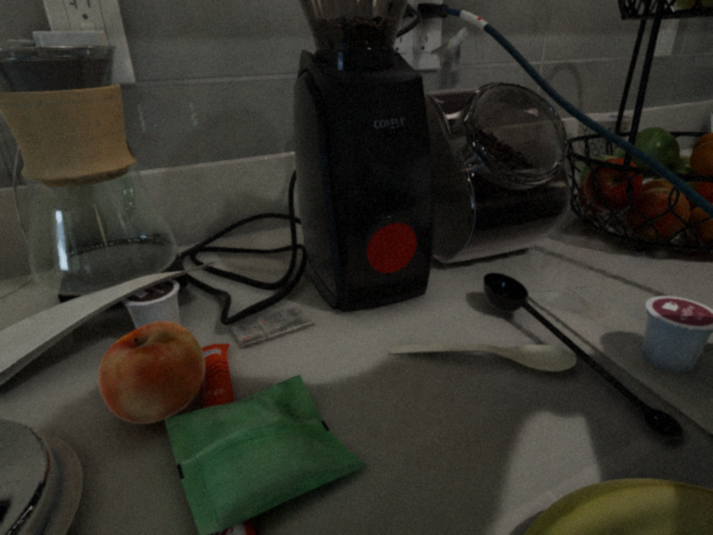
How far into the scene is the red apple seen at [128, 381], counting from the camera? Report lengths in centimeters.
28.9
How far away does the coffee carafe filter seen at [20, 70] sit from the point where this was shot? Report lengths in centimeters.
36.2
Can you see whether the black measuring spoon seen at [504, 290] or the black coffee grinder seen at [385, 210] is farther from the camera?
black measuring spoon
